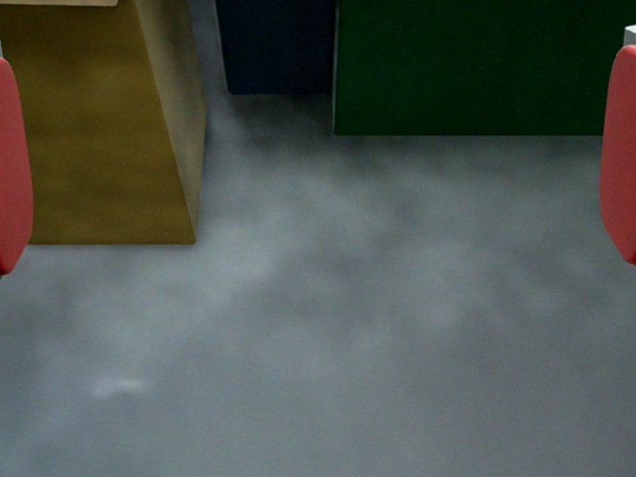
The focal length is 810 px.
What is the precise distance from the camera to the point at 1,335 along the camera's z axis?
1096 mm

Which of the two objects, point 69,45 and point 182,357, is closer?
point 69,45

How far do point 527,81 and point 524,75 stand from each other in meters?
0.014

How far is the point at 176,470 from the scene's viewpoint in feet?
3.322

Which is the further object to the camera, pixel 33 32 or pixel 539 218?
pixel 539 218

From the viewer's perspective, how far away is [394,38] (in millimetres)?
1063

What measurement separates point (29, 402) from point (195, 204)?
1.130 feet

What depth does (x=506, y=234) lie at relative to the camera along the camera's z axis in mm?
1179

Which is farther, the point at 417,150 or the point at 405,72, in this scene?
the point at 417,150

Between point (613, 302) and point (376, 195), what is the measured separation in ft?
1.209

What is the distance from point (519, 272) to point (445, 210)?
0.142 meters

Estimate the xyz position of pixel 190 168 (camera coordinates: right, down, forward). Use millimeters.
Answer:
(-174, -95, 1098)

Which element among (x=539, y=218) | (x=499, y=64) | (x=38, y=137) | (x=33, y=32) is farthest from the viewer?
(x=539, y=218)

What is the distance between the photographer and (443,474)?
1.014 meters

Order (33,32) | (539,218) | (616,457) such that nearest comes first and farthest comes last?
(33,32), (616,457), (539,218)

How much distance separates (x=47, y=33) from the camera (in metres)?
0.780

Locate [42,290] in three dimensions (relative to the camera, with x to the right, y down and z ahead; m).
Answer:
(-0.385, 0.073, 1.129)

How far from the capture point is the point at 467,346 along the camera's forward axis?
3.594 feet

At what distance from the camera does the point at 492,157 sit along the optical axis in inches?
48.98

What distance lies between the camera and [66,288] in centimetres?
113.0

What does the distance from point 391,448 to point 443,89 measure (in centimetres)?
50.4

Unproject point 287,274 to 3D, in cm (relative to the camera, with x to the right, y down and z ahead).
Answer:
(-4.3, 5.1, 114.5)

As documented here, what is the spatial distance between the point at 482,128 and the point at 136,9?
0.645 m
